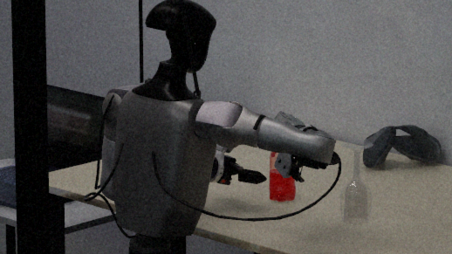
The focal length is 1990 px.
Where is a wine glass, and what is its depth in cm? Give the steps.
Position in the image: (358, 210)
Edges: (355, 225), (357, 140)
Span in pixels = √((357 − 355)² + (225 − 140)²) = 85 px
Real span ≈ 18.4 cm
Depth = focal length × real span / span in pixels = 1990 × 18.4 / 85 = 430.8 cm
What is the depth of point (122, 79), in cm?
562.0
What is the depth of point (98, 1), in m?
5.629
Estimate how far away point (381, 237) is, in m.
4.255
